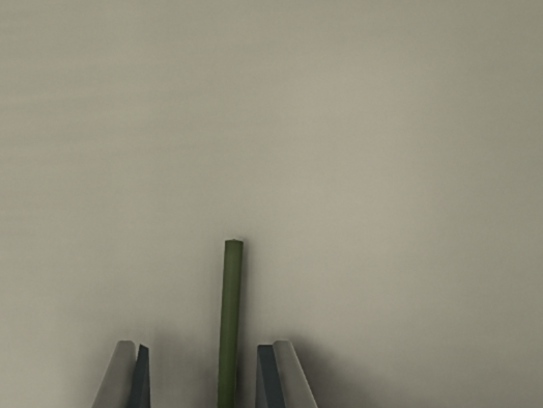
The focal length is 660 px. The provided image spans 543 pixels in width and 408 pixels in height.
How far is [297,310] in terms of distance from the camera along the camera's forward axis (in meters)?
0.140

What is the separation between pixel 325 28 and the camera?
13.8 centimetres

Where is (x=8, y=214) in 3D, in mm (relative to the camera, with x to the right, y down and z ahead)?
(-63, 2, 154)

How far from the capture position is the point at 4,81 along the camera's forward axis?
0.153 metres

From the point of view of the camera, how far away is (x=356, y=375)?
0.138 meters

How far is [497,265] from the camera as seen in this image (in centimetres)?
13.2

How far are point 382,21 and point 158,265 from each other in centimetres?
6.8

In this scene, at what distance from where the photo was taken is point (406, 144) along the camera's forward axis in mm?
135

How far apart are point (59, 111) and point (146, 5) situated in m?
0.030

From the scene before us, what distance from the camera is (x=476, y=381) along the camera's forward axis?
133mm

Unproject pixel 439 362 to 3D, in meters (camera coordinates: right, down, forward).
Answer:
(0.034, 0.032, 0.135)

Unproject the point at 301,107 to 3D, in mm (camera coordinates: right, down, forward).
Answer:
(6, -19, 139)

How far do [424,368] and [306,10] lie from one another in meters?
0.075

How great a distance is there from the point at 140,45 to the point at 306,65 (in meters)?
0.037

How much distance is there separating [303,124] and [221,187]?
0.022 meters

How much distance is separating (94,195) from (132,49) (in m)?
0.033

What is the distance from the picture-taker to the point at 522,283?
13.1cm

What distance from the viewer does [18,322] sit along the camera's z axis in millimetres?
154
